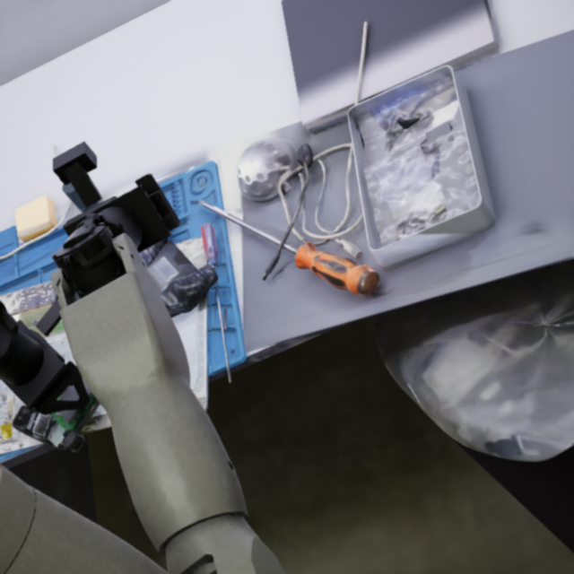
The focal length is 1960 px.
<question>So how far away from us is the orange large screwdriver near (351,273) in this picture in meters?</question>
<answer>Around 2.24 meters.</answer>
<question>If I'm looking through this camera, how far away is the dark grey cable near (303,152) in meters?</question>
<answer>That's 2.38 meters.</answer>
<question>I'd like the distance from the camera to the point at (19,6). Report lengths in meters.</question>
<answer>About 2.61 meters from the camera.</answer>
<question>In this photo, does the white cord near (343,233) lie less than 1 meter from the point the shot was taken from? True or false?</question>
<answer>False.</answer>
